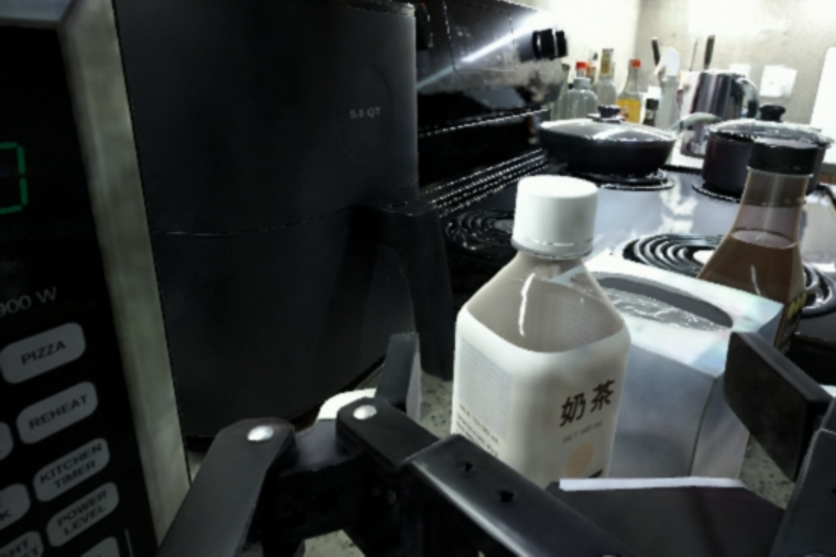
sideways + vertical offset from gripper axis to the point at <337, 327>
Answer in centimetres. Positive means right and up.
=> [-12.2, -9.0]
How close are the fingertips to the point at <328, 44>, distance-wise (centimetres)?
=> 25.5
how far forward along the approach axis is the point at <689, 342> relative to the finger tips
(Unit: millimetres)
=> 94
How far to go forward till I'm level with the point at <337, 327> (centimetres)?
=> 21.3
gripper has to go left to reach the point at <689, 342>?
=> No.
